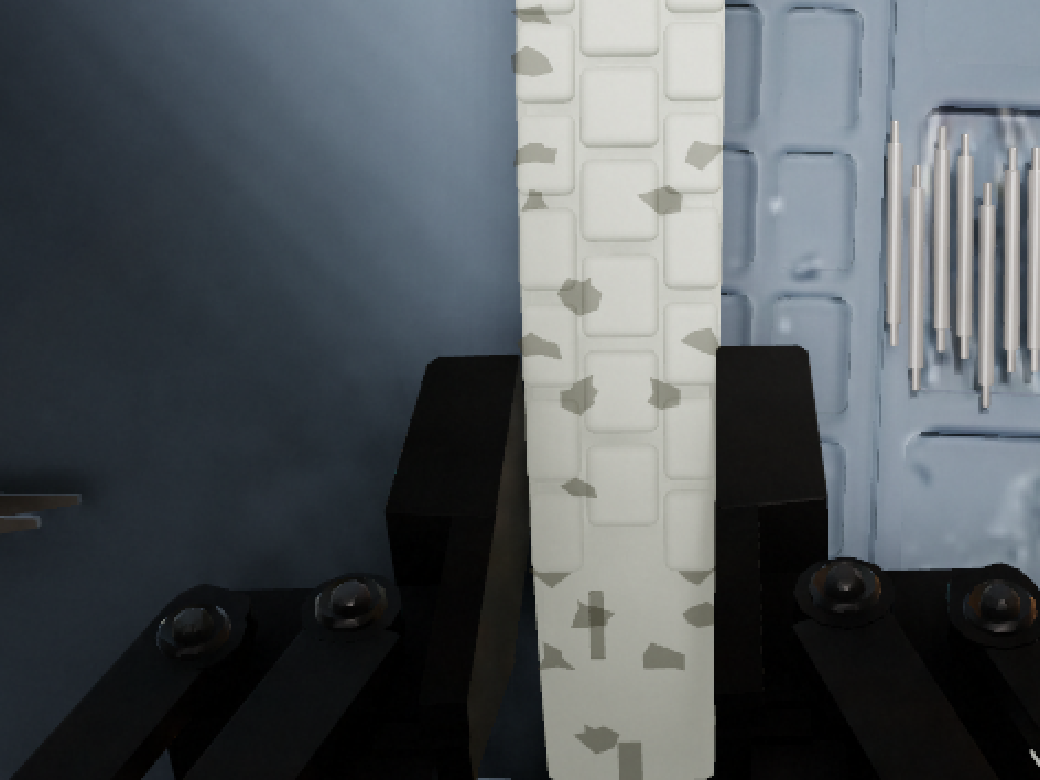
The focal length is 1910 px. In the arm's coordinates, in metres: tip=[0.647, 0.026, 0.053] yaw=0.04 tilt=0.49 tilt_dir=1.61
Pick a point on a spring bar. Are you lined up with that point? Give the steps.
Spring bar: pixel (913, 329)
Where the gripper would land: (633, 394)
Error right in the image ≈ 0.024 m
Error up in the image ≈ 0.006 m
Image right, in the arm's axes = (cos(yaw), sin(yaw)) = (cos(0.04), sin(0.04)) = (0.999, 0.040)
Image up, in the arm's axes = (-sin(yaw), cos(yaw)) = (-0.040, 0.999)
Move = error right × image right + error up × image up = 0.024 × (0.999, 0.040) + 0.006 × (-0.040, 0.999) = (0.024, 0.007) m
Target = tip + move = (0.647, 0.026) + (0.024, 0.007) = (0.671, 0.033) m
Distance to move = √(0.024² + 0.007²) = 0.025 m
Lined up (within 0.02 m)? 0.025 ≥ 0.02, so no
